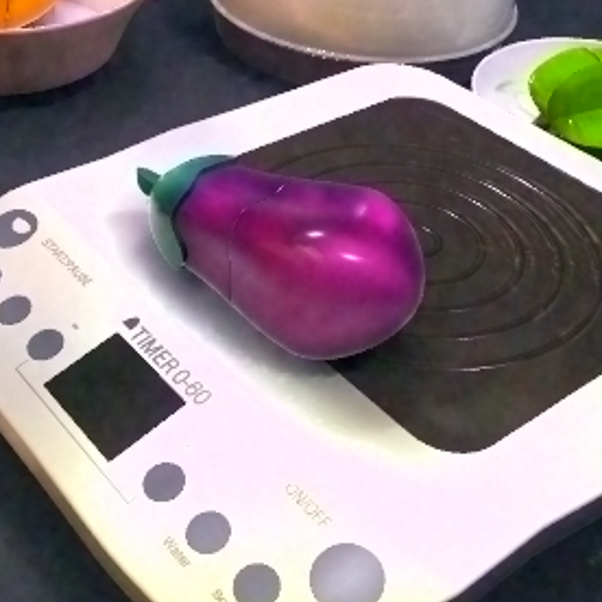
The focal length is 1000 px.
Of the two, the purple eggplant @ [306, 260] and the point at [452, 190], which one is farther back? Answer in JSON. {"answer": "point at [452, 190]"}
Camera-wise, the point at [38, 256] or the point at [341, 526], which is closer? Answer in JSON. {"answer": "point at [341, 526]"}
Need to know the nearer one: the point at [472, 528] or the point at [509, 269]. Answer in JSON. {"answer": "point at [472, 528]"}
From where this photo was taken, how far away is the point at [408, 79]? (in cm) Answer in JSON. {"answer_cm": 32.7}
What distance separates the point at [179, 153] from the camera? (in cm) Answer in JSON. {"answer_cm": 28.1}
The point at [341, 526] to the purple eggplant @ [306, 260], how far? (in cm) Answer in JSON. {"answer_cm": 5.2}
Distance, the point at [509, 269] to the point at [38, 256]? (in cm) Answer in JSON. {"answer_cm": 11.7}
